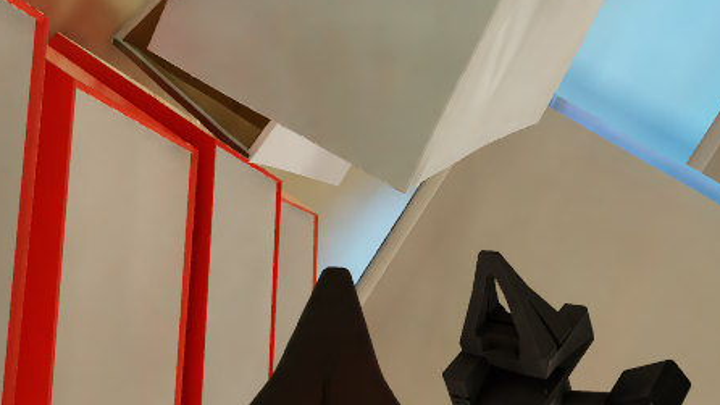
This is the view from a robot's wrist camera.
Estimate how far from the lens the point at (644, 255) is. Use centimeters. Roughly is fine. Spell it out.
one hundred one centimetres
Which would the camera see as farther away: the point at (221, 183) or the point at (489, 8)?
the point at (221, 183)
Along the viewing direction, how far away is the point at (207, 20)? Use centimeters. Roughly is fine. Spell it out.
twenty-eight centimetres
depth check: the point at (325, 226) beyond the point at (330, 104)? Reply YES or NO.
YES
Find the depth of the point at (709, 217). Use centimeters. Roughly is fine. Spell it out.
one hundred centimetres
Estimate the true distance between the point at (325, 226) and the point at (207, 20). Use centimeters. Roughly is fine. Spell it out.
eighty-six centimetres
